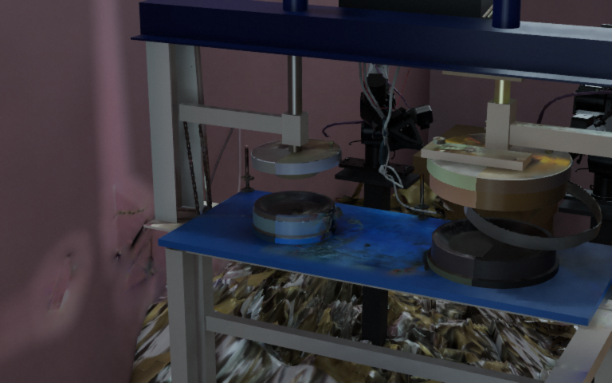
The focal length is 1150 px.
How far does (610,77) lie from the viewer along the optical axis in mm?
2285

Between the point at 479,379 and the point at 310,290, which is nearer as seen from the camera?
the point at 479,379

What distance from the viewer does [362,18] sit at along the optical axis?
8.239 ft

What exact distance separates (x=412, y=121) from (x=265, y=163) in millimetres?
410

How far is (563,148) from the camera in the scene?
95.61 inches

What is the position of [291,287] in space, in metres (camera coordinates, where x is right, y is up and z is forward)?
(-0.044, -0.287, 3.441)

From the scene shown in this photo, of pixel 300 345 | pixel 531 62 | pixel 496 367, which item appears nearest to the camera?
pixel 531 62

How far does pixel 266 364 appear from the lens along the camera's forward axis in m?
3.122

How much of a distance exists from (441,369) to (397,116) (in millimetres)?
619

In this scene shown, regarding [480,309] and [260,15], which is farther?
[480,309]

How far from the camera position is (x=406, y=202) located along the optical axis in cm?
433.5

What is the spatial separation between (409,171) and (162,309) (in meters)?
0.795

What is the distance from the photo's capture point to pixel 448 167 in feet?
7.970

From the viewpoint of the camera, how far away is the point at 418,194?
4.310m

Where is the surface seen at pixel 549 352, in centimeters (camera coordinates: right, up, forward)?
(73.3, -48.4, 347.1)

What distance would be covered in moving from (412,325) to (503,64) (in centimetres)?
118.3

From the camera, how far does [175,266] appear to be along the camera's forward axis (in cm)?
288.2
